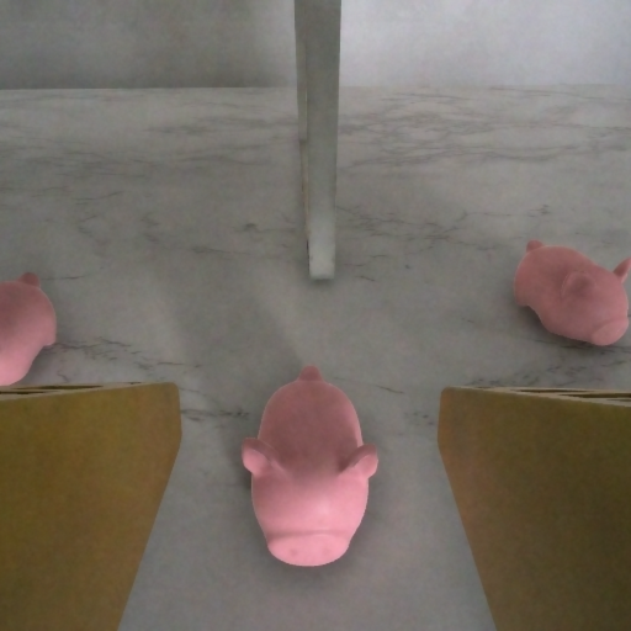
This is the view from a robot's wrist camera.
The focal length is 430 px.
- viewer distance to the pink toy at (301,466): 10.2 centimetres
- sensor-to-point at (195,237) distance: 23.9 centimetres
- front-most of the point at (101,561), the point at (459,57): The point at (101,561)
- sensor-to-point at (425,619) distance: 10.1 centimetres
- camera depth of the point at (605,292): 16.1 centimetres
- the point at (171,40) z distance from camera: 49.2 centimetres
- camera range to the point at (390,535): 11.5 centimetres
